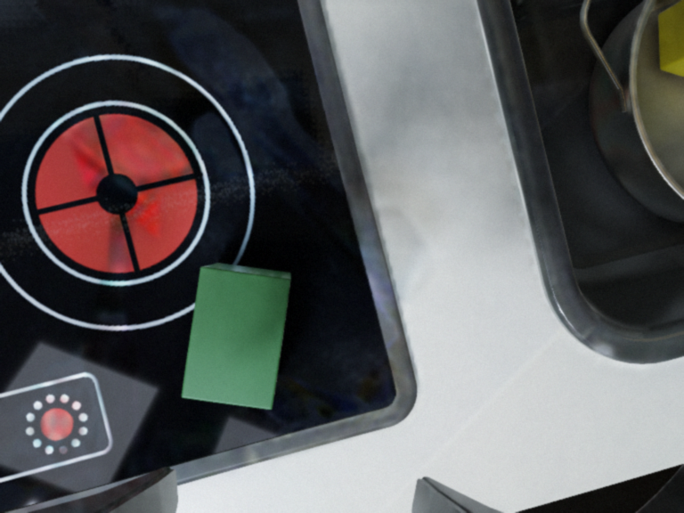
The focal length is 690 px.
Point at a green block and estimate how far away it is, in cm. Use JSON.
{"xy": [250, 303], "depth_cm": 19.7}
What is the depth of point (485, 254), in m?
0.25
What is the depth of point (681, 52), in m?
0.29
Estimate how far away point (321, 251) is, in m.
0.24
